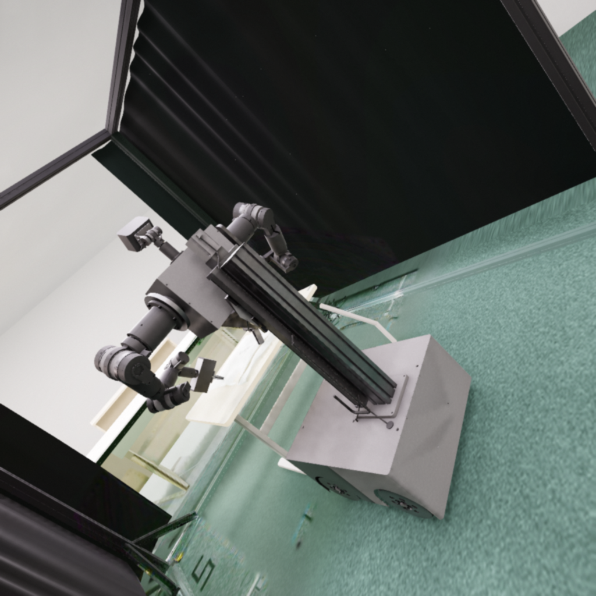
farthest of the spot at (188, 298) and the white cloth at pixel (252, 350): the white cloth at pixel (252, 350)
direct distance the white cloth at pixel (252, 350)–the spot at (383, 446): 78.5cm
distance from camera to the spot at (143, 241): 117.6cm
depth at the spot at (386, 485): 109.4cm
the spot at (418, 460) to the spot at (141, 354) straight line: 90.8cm
